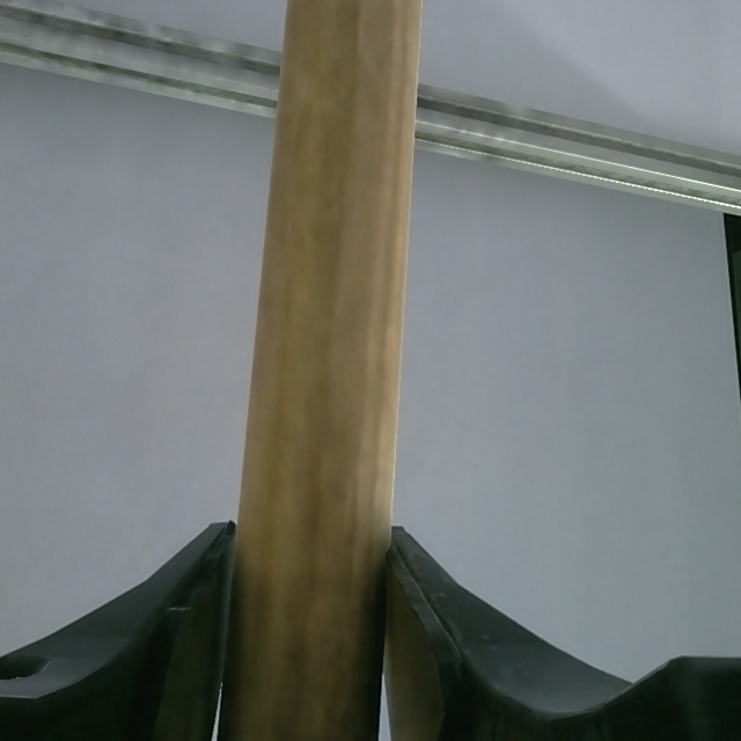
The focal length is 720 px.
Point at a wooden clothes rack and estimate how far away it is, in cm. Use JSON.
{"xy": [343, 202], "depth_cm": 12.9}
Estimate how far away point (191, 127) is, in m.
0.467
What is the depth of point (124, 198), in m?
0.444
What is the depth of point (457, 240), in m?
0.484
